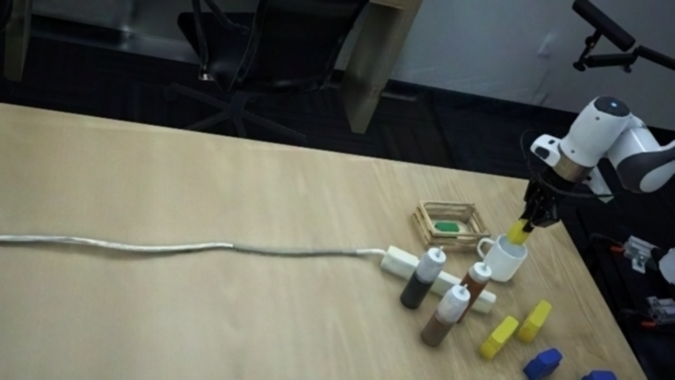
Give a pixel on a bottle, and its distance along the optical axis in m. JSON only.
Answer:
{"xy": [423, 286], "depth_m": 1.558}

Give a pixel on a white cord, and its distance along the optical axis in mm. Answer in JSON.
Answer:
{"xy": [139, 248], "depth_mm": 1461}

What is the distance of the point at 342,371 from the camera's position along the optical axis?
1.43m

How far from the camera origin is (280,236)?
164.6 cm

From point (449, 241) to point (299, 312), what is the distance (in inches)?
17.93

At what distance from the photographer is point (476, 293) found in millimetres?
1556

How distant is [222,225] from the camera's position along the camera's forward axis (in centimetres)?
161.2

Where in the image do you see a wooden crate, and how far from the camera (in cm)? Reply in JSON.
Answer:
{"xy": [468, 242], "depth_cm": 179.2}

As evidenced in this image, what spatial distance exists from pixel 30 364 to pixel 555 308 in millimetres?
1159

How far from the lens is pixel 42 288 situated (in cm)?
134.6

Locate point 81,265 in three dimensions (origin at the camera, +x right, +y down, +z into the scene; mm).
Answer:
(-487, 143, 1412)

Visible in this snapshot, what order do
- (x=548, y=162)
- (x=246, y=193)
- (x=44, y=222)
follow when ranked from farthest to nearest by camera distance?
1. (x=246, y=193)
2. (x=548, y=162)
3. (x=44, y=222)

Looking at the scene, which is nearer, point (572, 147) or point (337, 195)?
point (572, 147)

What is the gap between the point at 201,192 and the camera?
166.8cm

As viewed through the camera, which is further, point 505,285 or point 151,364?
point 505,285

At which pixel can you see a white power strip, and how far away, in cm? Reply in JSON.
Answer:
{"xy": [405, 260], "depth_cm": 164.3}

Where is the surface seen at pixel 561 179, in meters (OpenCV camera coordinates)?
(0.472, -0.023, 1.567)

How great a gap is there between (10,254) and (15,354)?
8.69 inches

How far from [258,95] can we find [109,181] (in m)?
1.08

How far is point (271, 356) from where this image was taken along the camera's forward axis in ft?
4.59

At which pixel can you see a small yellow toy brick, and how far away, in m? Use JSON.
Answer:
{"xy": [513, 238], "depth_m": 1.703}

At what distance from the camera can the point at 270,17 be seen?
2366 millimetres

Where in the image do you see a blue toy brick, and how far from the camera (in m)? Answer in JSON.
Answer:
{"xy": [547, 361], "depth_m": 1.540}
